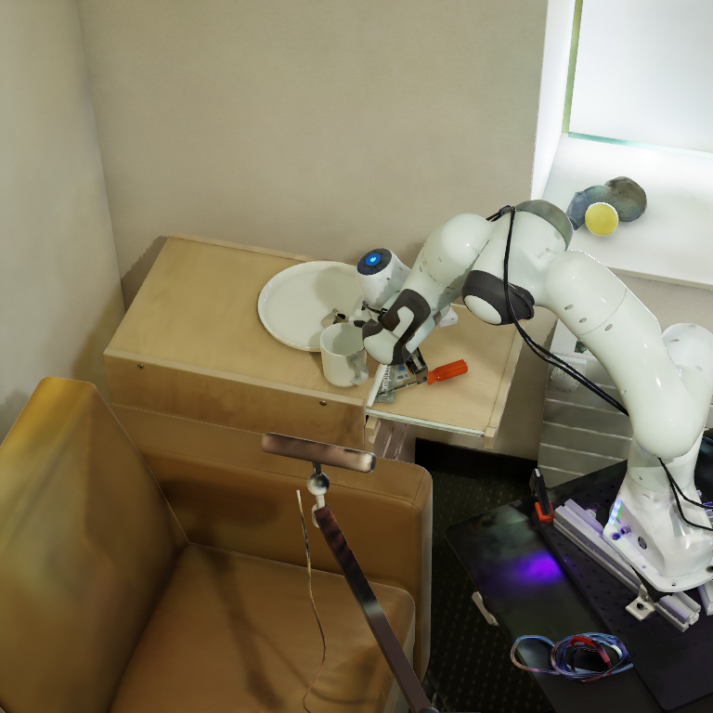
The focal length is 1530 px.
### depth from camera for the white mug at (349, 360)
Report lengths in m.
2.94 m

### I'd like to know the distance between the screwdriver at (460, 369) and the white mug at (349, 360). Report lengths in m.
0.25 m

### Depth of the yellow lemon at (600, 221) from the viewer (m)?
3.21 m

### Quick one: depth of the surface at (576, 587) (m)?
2.65 m

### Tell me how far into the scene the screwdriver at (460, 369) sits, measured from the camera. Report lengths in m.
3.05 m

